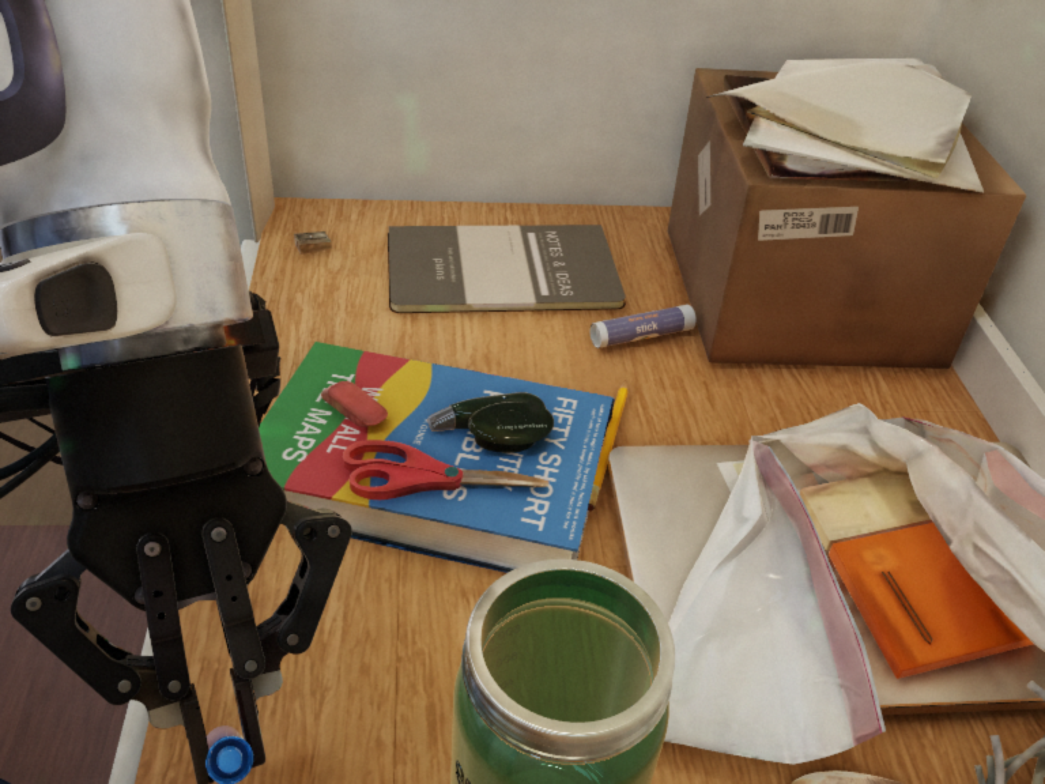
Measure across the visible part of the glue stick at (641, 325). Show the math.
Real size ≈ 8.2 cm
Edges: (590, 336), (684, 317)
Size in the image = √((684 - 590)² + (336 - 317)²) = 96 px
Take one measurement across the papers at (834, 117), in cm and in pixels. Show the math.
Real size ≈ 17.3 cm
Edges: (734, 110), (961, 126)
Size in the image = √((961 - 734)² + (126 - 110)²) = 228 px
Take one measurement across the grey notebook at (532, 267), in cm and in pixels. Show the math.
Real size ≈ 20.9 cm
Edges: (388, 269), (616, 267)
Size in the image = √((616 - 388)² + (269 - 267)²) = 228 px
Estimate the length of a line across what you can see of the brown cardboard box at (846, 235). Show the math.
Real size ≈ 28.3 cm
Edges: (672, 205), (997, 261)
Size in the image = √((997 - 672)² + (261 - 205)²) = 330 px
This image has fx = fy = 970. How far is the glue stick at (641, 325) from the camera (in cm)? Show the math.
Distance = focal length · real size / size in the image = 970 · 8.2 / 96 = 82.9 cm
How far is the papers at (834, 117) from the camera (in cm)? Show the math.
Distance = focal length · real size / size in the image = 970 · 17.3 / 228 = 73.6 cm
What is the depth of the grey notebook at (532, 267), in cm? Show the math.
Distance = focal length · real size / size in the image = 970 · 20.9 / 228 = 88.9 cm
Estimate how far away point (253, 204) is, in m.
0.89
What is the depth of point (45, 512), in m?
1.58
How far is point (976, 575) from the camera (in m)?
0.58
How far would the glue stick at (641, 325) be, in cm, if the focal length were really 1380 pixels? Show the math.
Distance = focal length · real size / size in the image = 1380 · 8.2 / 96 = 117.9 cm
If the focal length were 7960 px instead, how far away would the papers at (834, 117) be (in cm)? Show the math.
Distance = focal length · real size / size in the image = 7960 · 17.3 / 228 = 604.0 cm
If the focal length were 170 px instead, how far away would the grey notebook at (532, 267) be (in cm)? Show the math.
Distance = focal length · real size / size in the image = 170 · 20.9 / 228 = 15.6 cm
